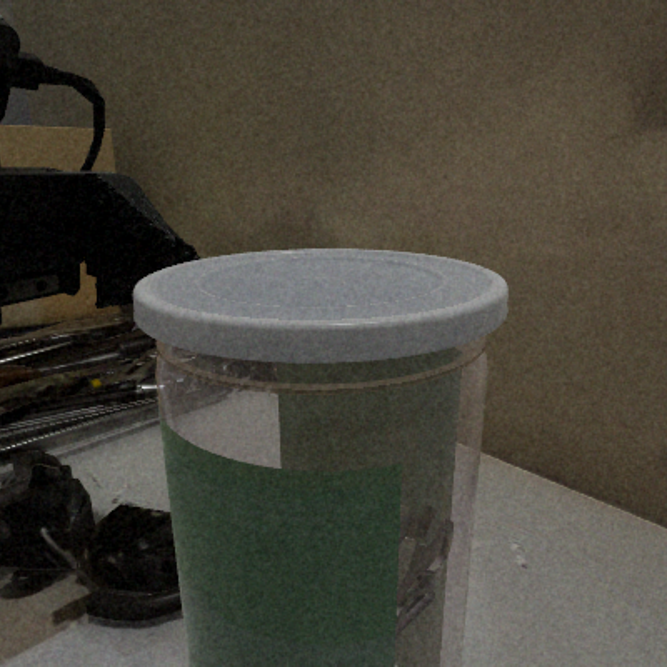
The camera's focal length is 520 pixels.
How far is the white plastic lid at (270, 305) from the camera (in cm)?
10.5
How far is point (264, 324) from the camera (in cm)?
8.8
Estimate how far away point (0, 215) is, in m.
0.220
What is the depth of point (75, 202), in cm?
25.0
